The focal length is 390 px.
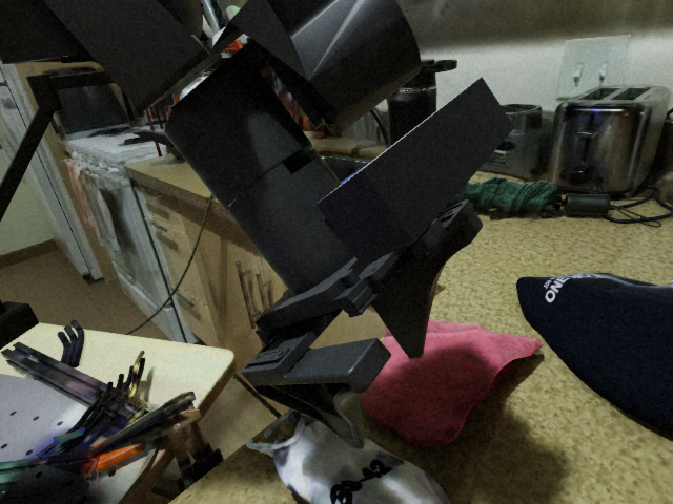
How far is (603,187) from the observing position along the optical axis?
0.688 metres

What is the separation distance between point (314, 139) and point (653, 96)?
1017 millimetres

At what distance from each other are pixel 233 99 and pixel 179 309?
1676 millimetres

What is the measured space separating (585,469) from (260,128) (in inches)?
12.50

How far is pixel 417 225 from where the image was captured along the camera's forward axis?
0.113 meters

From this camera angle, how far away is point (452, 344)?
0.365 metres

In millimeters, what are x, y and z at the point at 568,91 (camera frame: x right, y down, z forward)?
(520, -360, 885)

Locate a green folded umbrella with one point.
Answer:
[498,195]

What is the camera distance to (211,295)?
131.5 cm

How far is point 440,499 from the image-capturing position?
256mm

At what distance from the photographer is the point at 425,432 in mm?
300

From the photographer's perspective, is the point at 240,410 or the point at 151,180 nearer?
the point at 151,180

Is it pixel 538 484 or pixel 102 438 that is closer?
pixel 538 484

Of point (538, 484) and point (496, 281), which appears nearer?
point (538, 484)

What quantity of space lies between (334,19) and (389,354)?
14.3cm

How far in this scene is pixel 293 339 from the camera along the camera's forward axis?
0.210 meters

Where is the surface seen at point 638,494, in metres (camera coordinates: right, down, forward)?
(0.203, 0.162, 0.264)

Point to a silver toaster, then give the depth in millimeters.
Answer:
(605, 152), 664 millimeters

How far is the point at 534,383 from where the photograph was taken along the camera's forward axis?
1.164 feet
